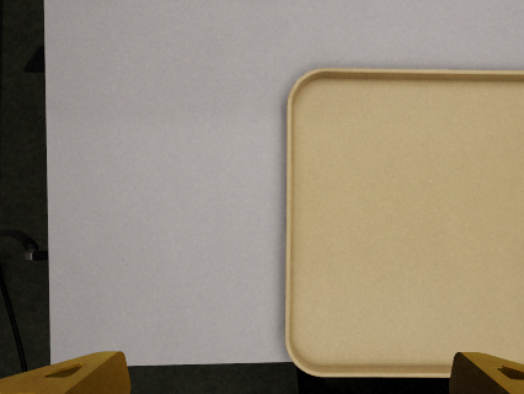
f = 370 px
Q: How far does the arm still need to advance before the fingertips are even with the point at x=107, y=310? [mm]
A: Around 197 millimetres forward.
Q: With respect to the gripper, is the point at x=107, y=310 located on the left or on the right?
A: For the point at x=107, y=310, it's left.
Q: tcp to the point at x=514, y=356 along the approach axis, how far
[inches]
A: About 7.4 inches, forward only.
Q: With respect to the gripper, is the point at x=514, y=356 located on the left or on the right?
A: I'd say right.
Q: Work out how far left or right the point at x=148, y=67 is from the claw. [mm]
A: Roughly 127 millimetres to the left.
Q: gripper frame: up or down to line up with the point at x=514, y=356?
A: To aim directly at the point at x=514, y=356, the end effector must shift, in its own frame, down.
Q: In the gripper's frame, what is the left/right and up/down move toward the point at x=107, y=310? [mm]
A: Move the gripper 161 millimetres to the left and 141 millimetres down.
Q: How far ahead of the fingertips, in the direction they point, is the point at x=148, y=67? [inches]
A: That'd be 10.9 inches.
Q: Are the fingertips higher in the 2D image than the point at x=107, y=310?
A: No.
